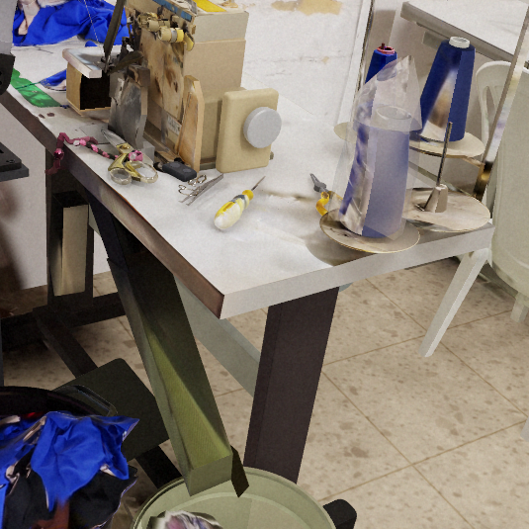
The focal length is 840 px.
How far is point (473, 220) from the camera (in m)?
1.183
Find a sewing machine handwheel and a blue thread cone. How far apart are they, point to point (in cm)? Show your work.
Sewing machine handwheel: at (256, 129), depth ≈ 126.1 cm
Blue thread cone: at (395, 136), depth ≈ 100.8 cm
Offset across the image ≈ 18.6 cm
Depth offset = 126.1 − 100.8 = 25.3 cm
Total distance = √(offset across the image² + depth offset²) = √(18.6² + 25.3²) = 31.4 cm
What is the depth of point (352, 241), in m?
1.099
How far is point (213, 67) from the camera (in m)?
1.263
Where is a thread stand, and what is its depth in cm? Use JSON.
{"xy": [459, 217], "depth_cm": 119.3}
